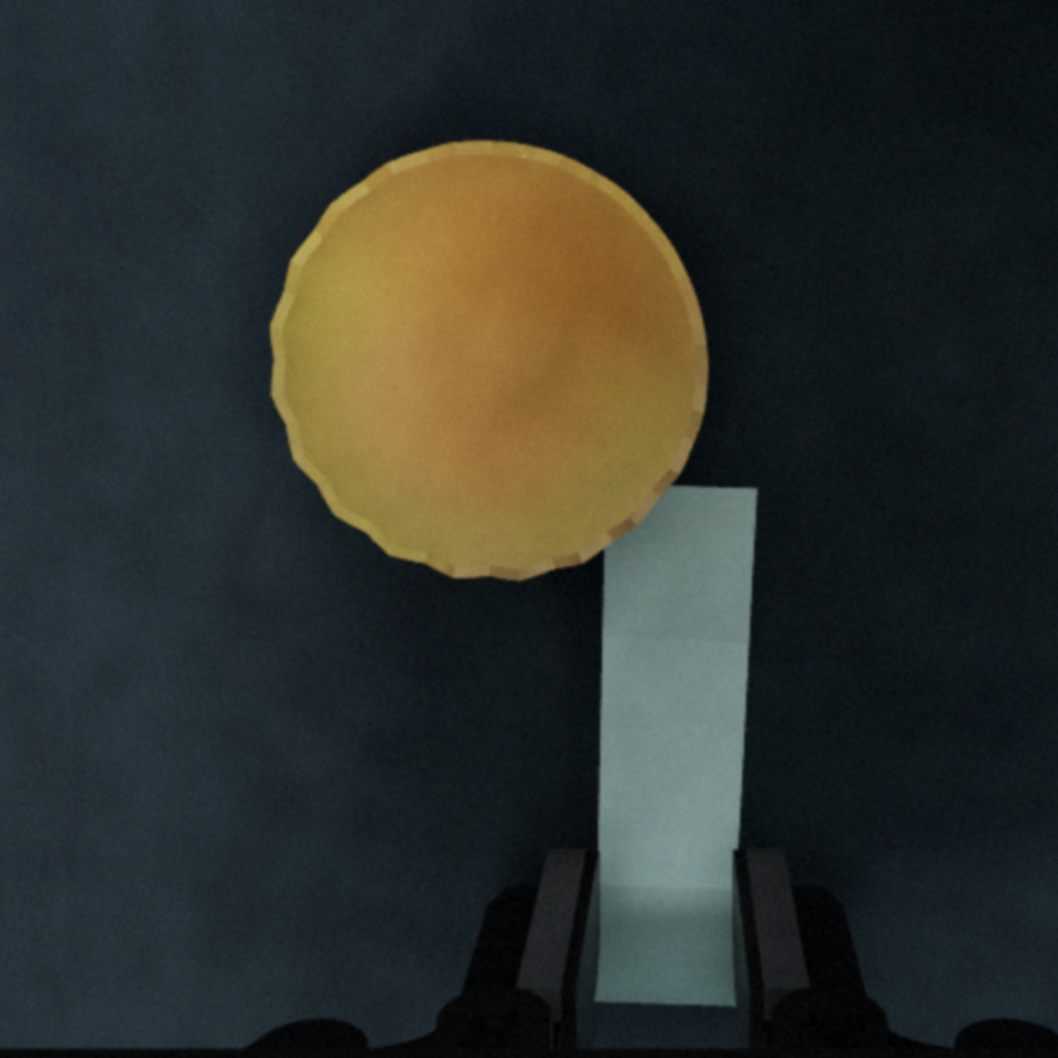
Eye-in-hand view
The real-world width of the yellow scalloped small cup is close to 4.7 centimeters.
